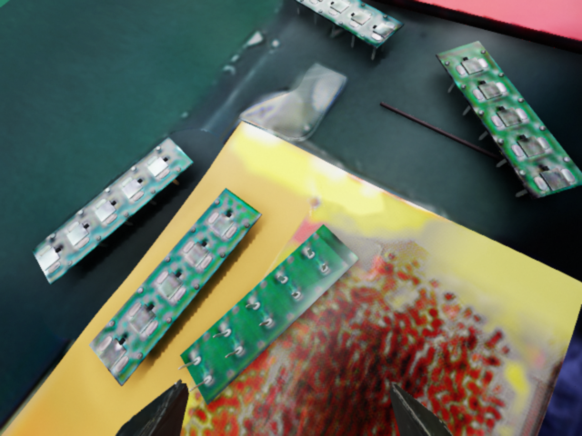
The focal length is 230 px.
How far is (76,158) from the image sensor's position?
0.264 m

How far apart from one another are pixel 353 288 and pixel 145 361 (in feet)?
0.583

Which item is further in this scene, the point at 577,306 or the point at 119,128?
the point at 119,128

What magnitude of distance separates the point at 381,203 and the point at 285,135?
0.116 metres

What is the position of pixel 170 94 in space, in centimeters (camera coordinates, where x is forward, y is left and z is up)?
(27.7, 14.3, 14.7)

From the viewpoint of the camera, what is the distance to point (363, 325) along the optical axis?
17.5 centimetres

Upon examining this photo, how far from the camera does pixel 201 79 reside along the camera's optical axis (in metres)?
0.279

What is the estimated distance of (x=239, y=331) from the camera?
0.594 ft

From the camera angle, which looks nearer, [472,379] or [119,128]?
[472,379]

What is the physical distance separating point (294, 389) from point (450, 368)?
0.359 ft

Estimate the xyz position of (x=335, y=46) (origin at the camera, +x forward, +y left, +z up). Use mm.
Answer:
(270, -51, 199)

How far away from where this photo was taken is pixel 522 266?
0.175m

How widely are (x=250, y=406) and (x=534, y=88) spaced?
37.5 cm

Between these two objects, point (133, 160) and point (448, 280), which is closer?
point (448, 280)

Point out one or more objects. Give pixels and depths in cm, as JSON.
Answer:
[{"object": "green circuit board", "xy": [205, 357], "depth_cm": 17.8}]

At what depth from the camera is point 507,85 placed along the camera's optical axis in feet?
0.658

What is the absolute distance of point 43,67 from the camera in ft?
1.045

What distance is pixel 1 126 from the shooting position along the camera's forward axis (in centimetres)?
29.3
